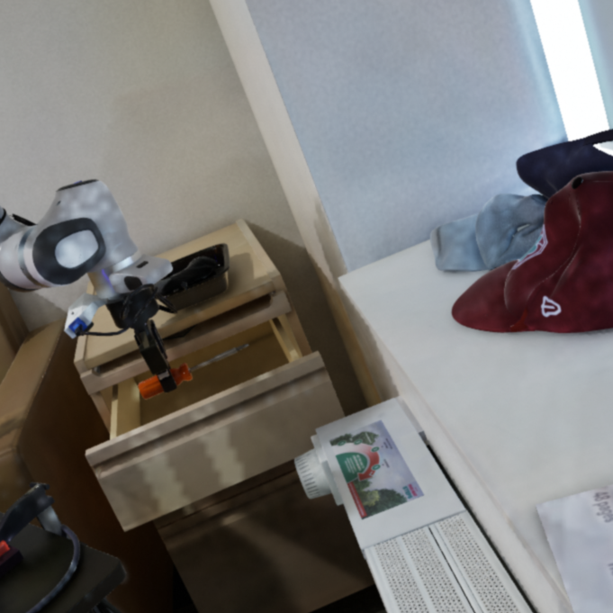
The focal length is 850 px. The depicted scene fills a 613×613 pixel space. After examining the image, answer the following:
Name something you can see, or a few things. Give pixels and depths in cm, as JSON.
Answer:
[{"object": "dark red cap", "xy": [601, 277], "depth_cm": 81.4}]

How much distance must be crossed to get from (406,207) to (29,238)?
0.544 m

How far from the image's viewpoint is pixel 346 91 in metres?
1.167

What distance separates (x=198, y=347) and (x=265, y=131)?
0.525 m

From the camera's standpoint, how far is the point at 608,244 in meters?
0.824

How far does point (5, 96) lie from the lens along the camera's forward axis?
1.831m

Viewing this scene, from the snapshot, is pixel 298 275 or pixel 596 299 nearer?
pixel 596 299

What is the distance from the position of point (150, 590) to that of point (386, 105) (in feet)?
3.681

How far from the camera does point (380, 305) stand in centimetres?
108.7

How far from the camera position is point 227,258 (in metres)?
1.572

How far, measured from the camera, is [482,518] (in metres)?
0.898

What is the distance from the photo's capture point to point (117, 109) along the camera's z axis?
6.157ft

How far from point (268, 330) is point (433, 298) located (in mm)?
790

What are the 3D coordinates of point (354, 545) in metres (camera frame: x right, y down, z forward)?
(0.091, 0.462, 1.659)

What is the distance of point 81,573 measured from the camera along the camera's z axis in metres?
0.826

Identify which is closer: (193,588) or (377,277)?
(377,277)

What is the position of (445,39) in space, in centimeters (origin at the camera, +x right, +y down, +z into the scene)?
(18.9, -36.6, 116.7)

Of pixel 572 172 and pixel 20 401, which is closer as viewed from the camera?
pixel 572 172
